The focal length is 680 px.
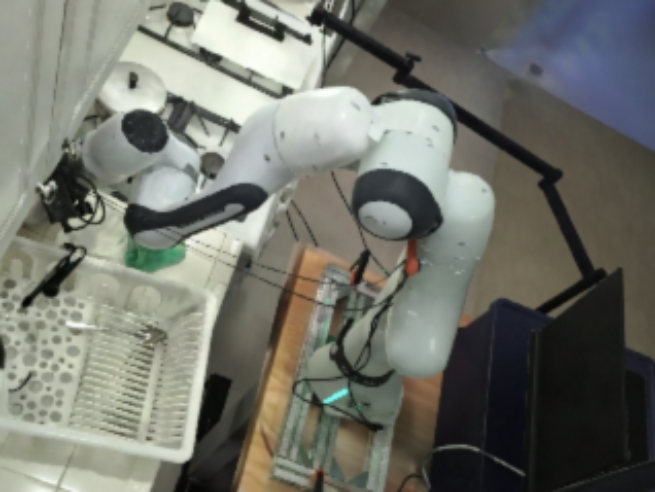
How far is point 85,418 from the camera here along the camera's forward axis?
111.3 cm

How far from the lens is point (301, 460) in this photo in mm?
1292

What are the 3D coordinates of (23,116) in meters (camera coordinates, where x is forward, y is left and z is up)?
(0.634, 0.287, 0.122)

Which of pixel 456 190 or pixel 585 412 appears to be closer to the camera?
pixel 456 190

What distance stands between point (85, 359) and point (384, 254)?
1.850 m

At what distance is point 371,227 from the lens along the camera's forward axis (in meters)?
0.874

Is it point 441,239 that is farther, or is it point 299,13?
point 299,13

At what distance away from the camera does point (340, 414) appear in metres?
1.365

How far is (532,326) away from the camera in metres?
1.524

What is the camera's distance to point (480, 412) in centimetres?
135.3

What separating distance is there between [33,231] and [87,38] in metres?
0.650

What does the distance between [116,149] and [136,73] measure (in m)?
0.573

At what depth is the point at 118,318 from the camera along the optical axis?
1239 millimetres

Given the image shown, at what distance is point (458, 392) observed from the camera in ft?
4.891

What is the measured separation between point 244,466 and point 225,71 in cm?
97.9

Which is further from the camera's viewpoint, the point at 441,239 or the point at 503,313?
the point at 503,313

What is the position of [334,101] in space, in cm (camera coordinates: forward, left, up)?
(86.7, -0.6, 17.4)

